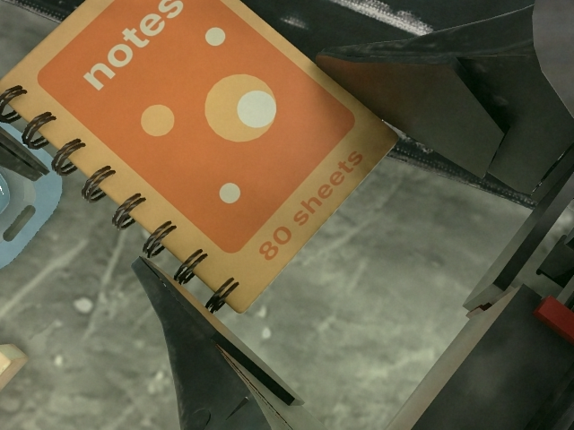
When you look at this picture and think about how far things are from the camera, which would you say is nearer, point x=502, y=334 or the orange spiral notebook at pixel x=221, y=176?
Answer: point x=502, y=334
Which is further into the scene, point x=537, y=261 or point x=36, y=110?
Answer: point x=36, y=110
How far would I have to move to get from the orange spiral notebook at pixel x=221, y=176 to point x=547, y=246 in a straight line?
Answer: 9.6 centimetres
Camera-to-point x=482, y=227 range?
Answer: 32.6 centimetres
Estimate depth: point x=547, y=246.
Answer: 13.0 centimetres
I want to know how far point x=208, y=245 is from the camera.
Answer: 18.3 centimetres
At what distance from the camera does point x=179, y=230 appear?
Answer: 18.4 centimetres
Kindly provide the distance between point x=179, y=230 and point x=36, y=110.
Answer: 5.8 centimetres
